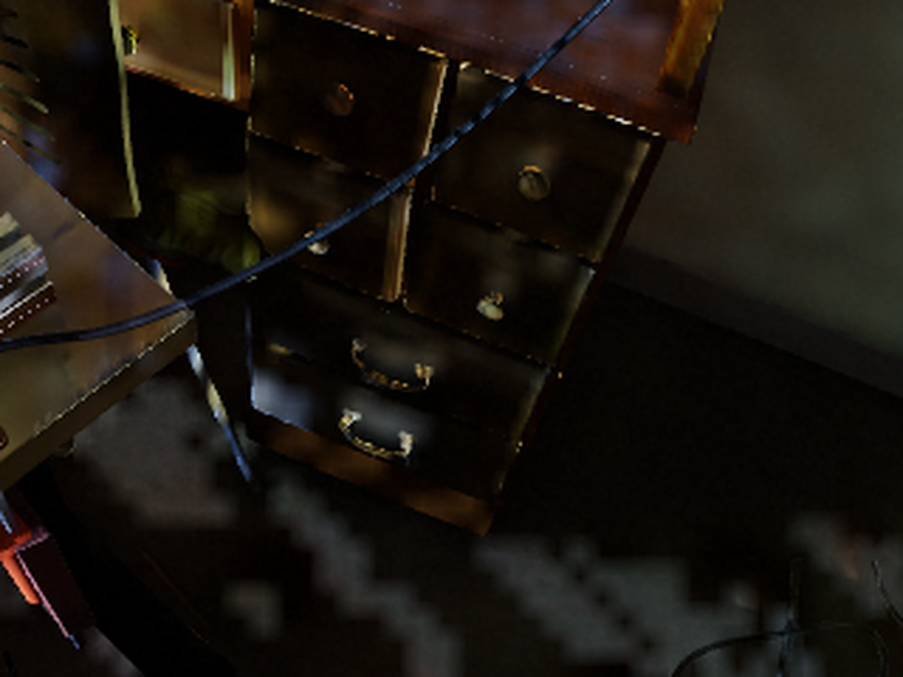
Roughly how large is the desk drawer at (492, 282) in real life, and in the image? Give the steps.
True size ≈ 16.6 cm
Edges: (415, 252), (577, 315)
Apparent size = √((577 - 415)² + (315 - 252)²) = 174 px
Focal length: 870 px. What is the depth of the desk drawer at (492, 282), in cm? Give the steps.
Depth = focal length × true size / apparent size = 870 × 16.6 / 174 = 83.0 cm
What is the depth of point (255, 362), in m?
1.058
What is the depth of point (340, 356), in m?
0.985
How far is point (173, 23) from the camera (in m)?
0.730
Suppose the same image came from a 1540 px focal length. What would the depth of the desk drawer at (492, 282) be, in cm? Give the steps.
Depth = focal length × true size / apparent size = 1540 × 16.6 / 174 = 146.9 cm
